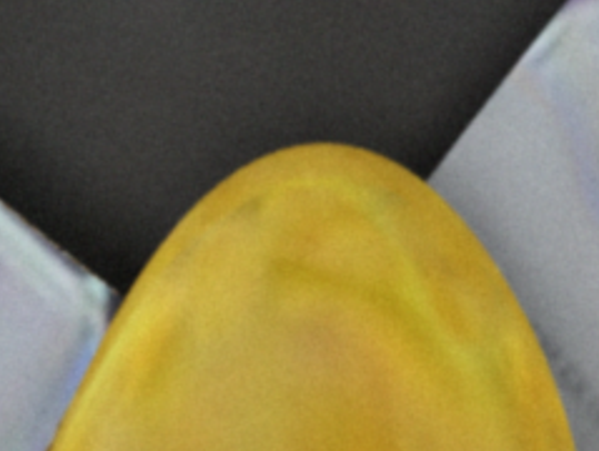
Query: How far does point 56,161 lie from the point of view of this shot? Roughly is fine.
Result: 15 centimetres
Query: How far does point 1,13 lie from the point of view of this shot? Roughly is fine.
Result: 16 centimetres
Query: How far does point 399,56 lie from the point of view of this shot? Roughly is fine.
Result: 15 centimetres
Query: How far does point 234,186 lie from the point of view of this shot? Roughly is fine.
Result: 11 centimetres
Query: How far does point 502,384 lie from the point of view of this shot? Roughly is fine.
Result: 10 centimetres
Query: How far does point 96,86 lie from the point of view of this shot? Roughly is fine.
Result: 16 centimetres
